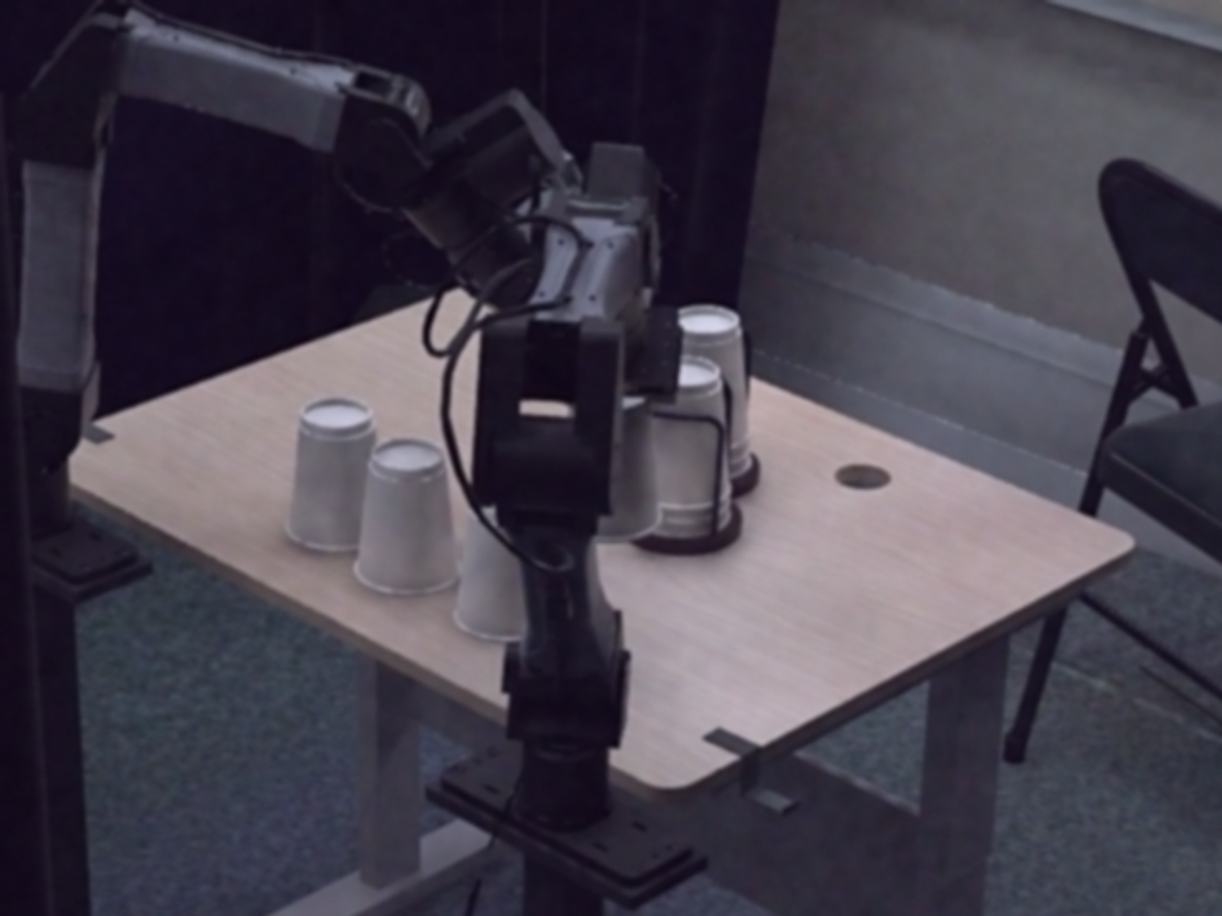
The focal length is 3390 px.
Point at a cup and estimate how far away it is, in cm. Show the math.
Pixel: (404, 551)
Endpoints: (407, 438), (407, 596)
Span in the image = 596 - 438 = 158 px
True span ≈ 13.1 cm
Depth = focal length * true span / span in the image = 3390 * 13.1 / 158 = 281.1 cm
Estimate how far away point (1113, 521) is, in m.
4.328
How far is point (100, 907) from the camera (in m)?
3.501
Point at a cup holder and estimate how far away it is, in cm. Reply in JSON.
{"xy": [697, 544], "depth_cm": 285.9}
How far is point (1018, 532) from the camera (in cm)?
292.9
